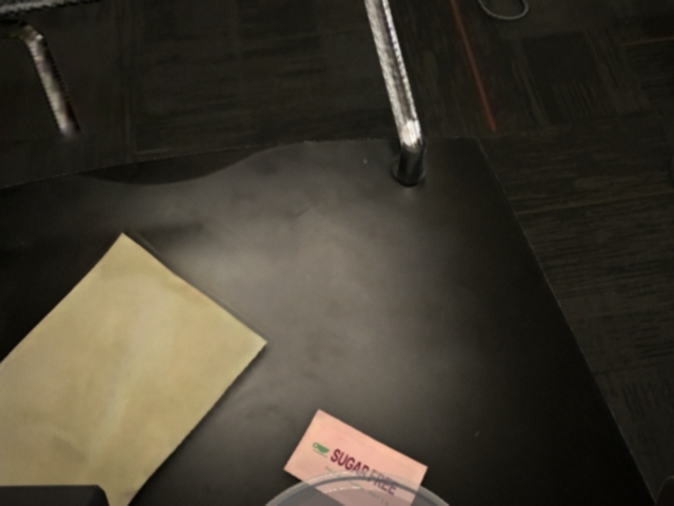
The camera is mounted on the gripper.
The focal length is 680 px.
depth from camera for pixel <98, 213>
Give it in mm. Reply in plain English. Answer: The depth of pixel <98, 213> is 405 mm.
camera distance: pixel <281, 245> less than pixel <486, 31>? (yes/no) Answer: Yes
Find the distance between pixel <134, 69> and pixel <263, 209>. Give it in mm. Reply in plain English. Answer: A string stretched from pixel <134, 69> to pixel <263, 209> would measure 1476 mm.
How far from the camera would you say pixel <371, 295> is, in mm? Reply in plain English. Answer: The distance between the camera and pixel <371, 295> comes out to 378 mm.
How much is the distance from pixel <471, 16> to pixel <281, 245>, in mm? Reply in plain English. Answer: The straight-line distance between pixel <471, 16> and pixel <281, 245> is 1596 mm.
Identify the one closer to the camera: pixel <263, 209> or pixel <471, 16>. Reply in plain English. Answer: Comparing pixel <263, 209> with pixel <471, 16>, the nearer to the camera is pixel <263, 209>.
